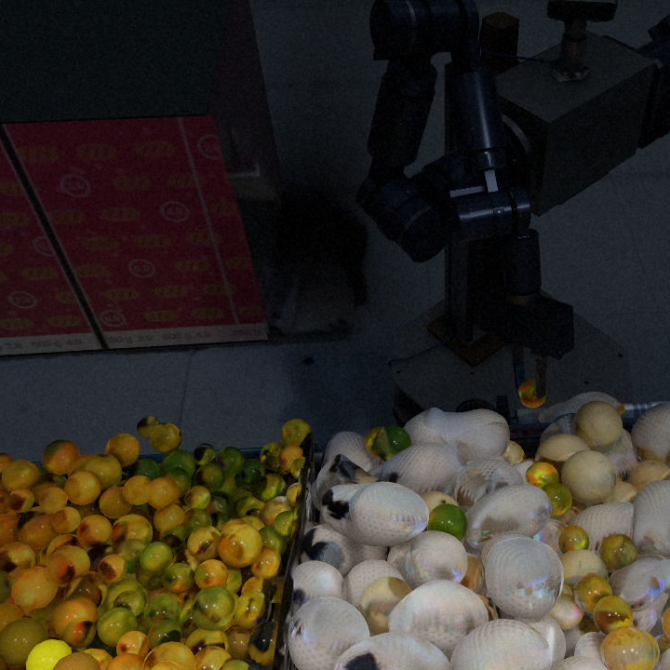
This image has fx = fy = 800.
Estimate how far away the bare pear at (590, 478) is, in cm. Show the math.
Physical size ≈ 8.3 cm
Opposite edges: (574, 453), (605, 499)
Size in pixels = sqrt((605 - 574)^2 + (499 - 453)^2) = 55 px
Depth = focal length * physical size / size in pixels = 800 * 8.3 / 55 = 120.7 cm
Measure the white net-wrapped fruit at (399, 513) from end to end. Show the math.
Physical size ≈ 11.1 cm
Opposite edges: (349, 513), (428, 513)
Size in pixels = 428 - 349 = 79 px
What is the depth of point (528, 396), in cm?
130.0
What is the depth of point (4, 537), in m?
1.180
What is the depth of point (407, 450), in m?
1.252
